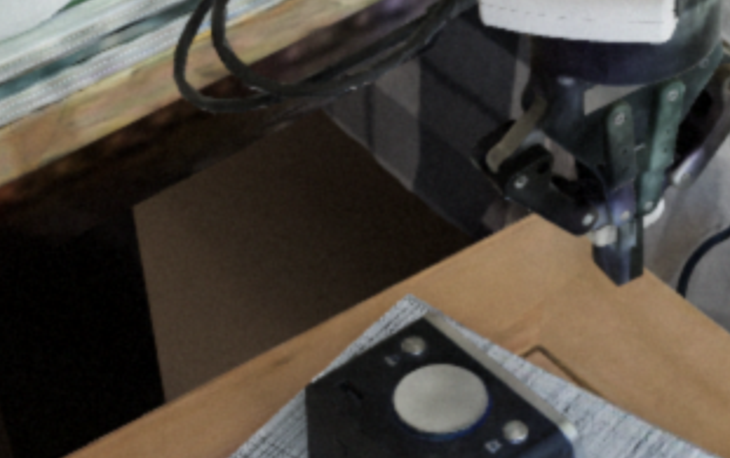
**What depth would a depth sensor at the camera report for the spot at pixel (38, 123)?
A. 15 in
B. 31 in
C. 4 in
D. 8 in**
B

**What's the range from the camera to the spot at pixel (710, 221)?
A. 79 in
B. 42 in**
B

**What's the range from the camera to the spot at pixel (179, 233)?
A. 151 in
B. 35 in
C. 72 in**
C

**How far off is the spot at pixel (418, 172) from the spot at pixel (179, 233)?
A. 22 in
B. 11 in**
A

**between the spot at pixel (430, 17) and the spot at pixel (181, 1) which is further from camera
A. the spot at pixel (181, 1)
B. the spot at pixel (430, 17)**
A

**Estimate how far from the lens the spot at pixel (259, 224) is.
A. 44 in
B. 73 in**
B

